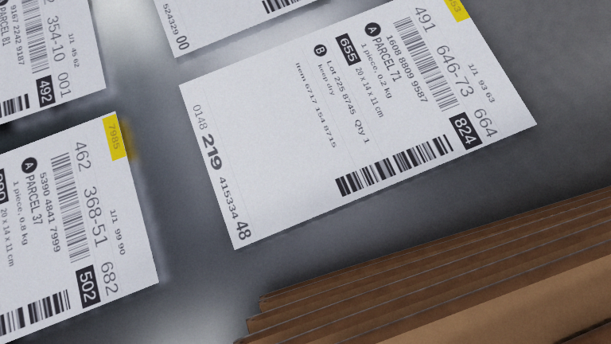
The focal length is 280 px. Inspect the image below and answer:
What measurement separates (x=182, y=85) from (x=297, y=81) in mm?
52

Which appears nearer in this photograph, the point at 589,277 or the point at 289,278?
the point at 589,277

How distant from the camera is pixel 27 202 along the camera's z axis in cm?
12.0

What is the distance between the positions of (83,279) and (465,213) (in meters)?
0.154

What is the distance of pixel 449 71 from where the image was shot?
122 mm

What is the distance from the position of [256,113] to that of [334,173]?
4.2cm

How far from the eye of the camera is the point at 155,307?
11.2cm

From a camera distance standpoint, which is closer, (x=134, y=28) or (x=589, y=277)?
(x=589, y=277)

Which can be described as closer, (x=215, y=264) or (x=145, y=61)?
(x=215, y=264)

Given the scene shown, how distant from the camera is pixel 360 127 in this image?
119mm

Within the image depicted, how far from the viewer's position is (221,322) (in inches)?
4.31

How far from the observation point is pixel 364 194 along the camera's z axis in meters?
0.113

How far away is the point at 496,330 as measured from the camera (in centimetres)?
6.2

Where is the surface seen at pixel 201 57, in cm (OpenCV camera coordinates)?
(-4.9, -5.4, 13.3)

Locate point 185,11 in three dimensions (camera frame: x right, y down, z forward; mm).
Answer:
(-57, -76, 135)

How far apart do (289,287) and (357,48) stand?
0.104 metres

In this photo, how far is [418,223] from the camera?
0.371 ft

